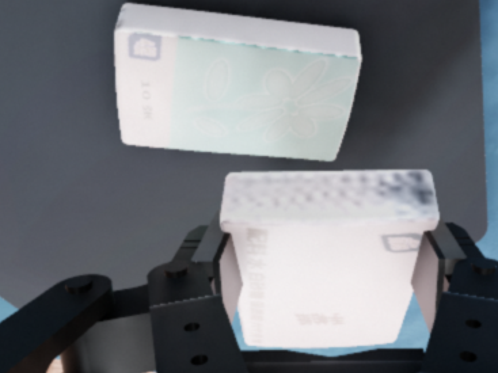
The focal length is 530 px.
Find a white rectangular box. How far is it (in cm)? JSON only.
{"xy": [345, 277], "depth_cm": 15.1}
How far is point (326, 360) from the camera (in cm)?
8.8
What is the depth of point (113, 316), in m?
0.106
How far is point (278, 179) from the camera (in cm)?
14.1
